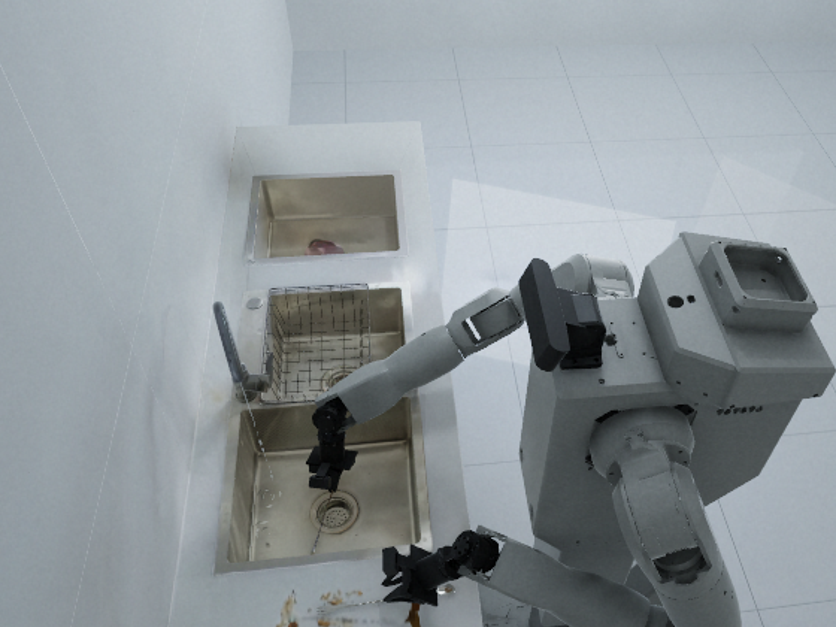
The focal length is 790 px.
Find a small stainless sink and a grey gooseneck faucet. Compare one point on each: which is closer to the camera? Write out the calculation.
Small stainless sink: at (296, 221), depth ≈ 245.6 cm
Grey gooseneck faucet: at (241, 375), depth ≈ 150.6 cm
Compare the depths: 150.6 < 245.6
Answer: grey gooseneck faucet
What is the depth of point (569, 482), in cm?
126.5
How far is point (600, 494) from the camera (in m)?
1.31
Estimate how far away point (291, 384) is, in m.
2.06
